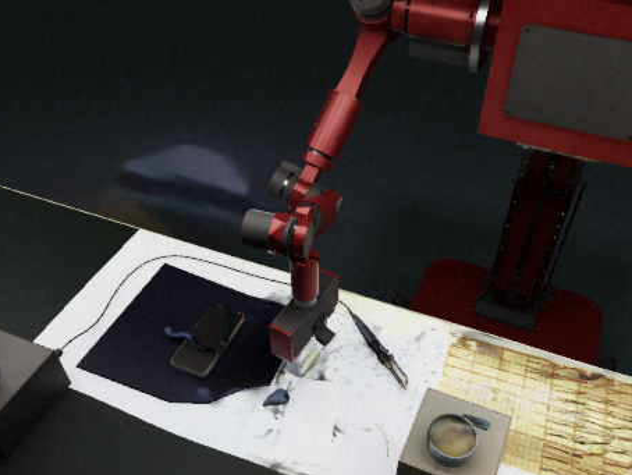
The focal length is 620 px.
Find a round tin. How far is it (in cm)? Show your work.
Position in the image: (453, 440)
Edge pixels: (451, 414), (451, 467)
Apparent span = 467 - 414 = 53 px
Actual span: about 7.7 cm
Distance = focal length * actual span / apparent span = 620 * 7.7 / 53 = 90.1 cm
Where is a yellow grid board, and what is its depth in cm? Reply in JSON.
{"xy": [563, 435], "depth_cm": 109.7}
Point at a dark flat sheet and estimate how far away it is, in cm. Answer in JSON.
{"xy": [137, 344], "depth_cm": 122.0}
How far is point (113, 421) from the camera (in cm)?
110.7
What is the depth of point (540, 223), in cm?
159.9
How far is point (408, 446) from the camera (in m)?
0.887
